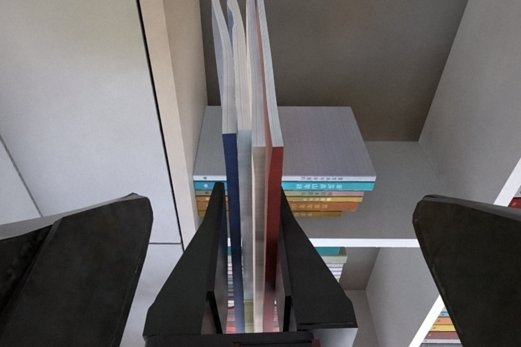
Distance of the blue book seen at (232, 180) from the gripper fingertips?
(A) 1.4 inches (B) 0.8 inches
A
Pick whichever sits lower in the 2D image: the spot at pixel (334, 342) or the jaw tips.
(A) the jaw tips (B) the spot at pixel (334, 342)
B
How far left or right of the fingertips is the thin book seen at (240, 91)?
Left by 0.5 inches.
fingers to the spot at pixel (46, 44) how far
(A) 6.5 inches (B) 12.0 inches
B
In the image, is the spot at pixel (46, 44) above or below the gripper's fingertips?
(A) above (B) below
A
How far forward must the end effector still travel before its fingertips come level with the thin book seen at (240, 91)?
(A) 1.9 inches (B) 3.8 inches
A
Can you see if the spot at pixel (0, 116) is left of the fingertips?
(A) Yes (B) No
A
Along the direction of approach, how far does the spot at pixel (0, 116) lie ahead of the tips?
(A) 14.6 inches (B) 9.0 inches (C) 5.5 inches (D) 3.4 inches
B
